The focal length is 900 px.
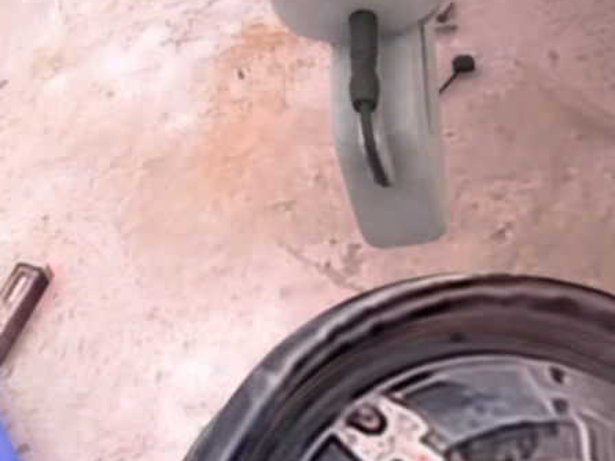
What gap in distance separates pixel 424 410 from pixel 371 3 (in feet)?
0.52

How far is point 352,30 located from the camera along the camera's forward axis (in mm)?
357

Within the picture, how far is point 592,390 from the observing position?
34.1 cm

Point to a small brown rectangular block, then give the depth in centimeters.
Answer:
(30, 272), 57.5 centimeters

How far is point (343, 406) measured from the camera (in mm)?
301

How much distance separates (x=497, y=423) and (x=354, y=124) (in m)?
0.12

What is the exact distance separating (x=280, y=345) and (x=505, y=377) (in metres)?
0.09

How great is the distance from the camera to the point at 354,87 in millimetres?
338

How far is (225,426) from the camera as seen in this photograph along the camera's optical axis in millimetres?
262

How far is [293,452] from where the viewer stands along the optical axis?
0.946 ft

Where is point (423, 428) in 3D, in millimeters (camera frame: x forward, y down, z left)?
(300, 65, -37)

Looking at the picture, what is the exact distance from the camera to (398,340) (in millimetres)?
318

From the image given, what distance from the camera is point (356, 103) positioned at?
33.7cm

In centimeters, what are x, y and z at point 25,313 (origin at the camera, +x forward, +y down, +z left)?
(56.6, 5.4, 18.3)
